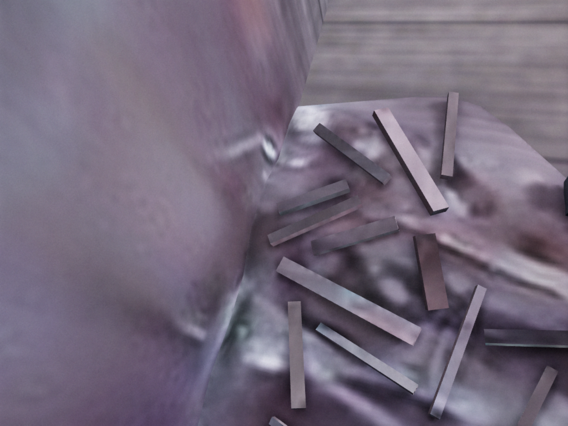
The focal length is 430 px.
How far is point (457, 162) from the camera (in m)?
0.486
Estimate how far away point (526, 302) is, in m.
0.402
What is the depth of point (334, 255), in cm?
45.3
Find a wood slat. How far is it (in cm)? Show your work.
Pixel: (295, 359)
Opposite edges: (293, 301), (298, 408)
Size in pixels = √((298 - 293)² + (408 - 301)²) = 107 px
Physical size ≈ 10.1 cm
Depth = focal length · physical size / size in pixels = 430 · 10.1 / 107 = 40.6 cm
